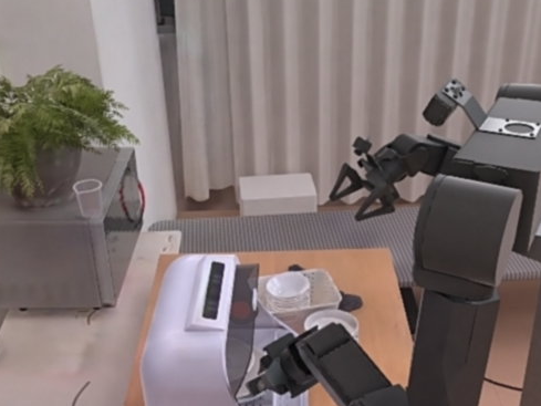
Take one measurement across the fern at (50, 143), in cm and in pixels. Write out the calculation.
Physical span ≈ 34.0 cm
Endpoints: (22, 205), (82, 76)
Span in pixels = √((82 - 22)² + (205 - 76)²) = 142 px
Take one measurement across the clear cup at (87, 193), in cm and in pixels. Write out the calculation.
Physical span ≈ 9.1 cm
Endpoints: (87, 180), (88, 217)
Span in pixels = √((88 - 87)² + (217 - 180)²) = 37 px
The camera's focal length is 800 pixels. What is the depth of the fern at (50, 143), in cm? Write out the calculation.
Distance = focal length × physical span / span in pixels = 800 × 34.0 / 142 = 191.5 cm
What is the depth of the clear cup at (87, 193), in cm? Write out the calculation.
Distance = focal length × physical span / span in pixels = 800 × 9.1 / 37 = 196.8 cm
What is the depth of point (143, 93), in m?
3.056
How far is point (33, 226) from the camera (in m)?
1.873
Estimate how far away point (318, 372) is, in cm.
122.8
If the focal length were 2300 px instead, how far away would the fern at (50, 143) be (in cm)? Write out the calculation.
Distance = focal length × physical span / span in pixels = 2300 × 34.0 / 142 = 550.7 cm
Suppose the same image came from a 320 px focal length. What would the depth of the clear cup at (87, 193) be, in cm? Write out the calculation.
Distance = focal length × physical span / span in pixels = 320 × 9.1 / 37 = 78.7 cm
